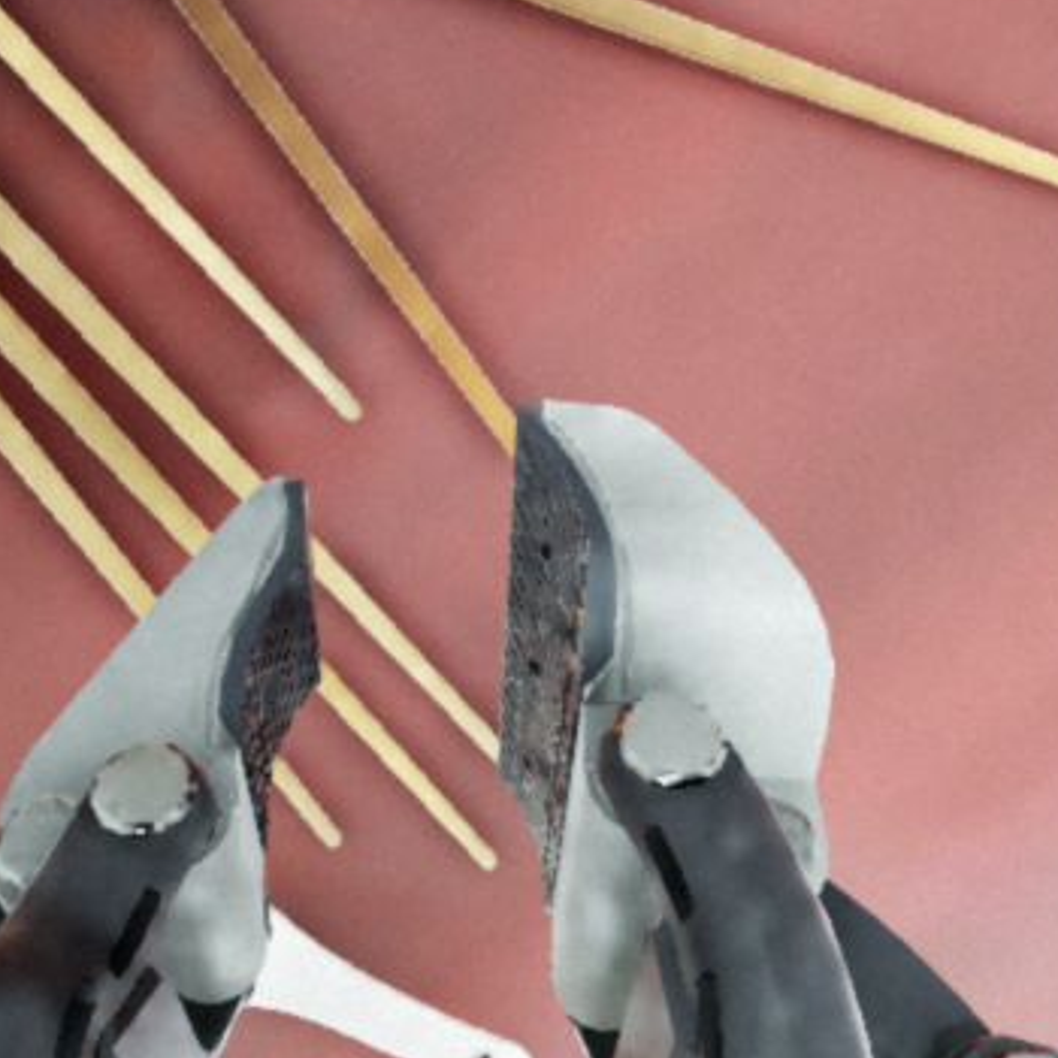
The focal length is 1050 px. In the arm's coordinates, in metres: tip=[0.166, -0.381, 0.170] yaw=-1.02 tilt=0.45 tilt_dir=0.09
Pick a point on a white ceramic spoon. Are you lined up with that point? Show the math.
White ceramic spoon: pixel (306, 971)
Where the gripper would land: (316, 320)
Gap right in the picture: about -0.014 m
Gap up in the picture: about -0.168 m
Picture right, in the arm's axes = (cos(yaw), sin(yaw)) = (cos(-1.02), sin(-1.02)) = (0.523, -0.852)
Picture up, in the arm's axes = (-sin(yaw), cos(yaw)) = (0.852, 0.523)
Move = gap right * picture right + gap up * picture up = -0.014 * (0.523, -0.852) + (-0.168) * (0.852, 0.523) = (-0.150, -0.076) m
Target = tip + move = (0.166, -0.381) + (-0.150, -0.076) = (0.016, -0.457) m
Distance to move = sqrt((-0.150)^2 + (-0.076)^2) = 0.168 m
Lined up (within 0.02 m)? 0.168 >= 0.02, so no
